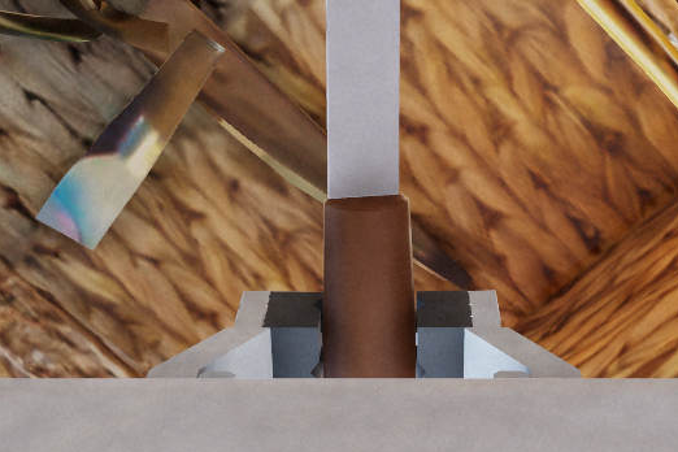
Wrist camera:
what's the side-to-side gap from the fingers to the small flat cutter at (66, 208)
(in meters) From here, 0.120 m left.
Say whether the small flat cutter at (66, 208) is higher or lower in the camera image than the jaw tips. The small flat cutter at (66, 208) is higher in the camera image.
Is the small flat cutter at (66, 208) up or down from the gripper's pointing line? Move down.
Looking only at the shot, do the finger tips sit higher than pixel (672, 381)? Yes.
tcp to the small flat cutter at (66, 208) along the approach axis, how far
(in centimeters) Still 21.6 cm.
